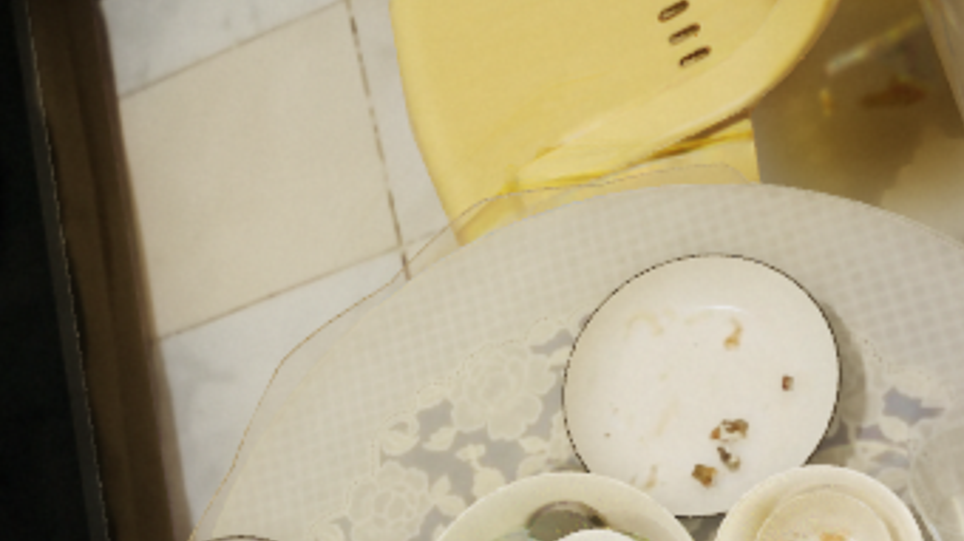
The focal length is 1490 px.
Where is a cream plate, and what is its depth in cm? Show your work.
Pixel: (673, 355)
Opposite edges: (587, 321), (822, 442)
Size in pixels = √((822 − 587)² + (442 − 321)²) = 264 px
Physical size ≈ 20.1 cm
Depth = focal length × physical size ÷ size in pixels = 1490 × 20.1 ÷ 264 = 113.4 cm
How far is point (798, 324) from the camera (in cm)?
108.9
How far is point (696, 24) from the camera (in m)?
1.590
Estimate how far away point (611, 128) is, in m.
1.339
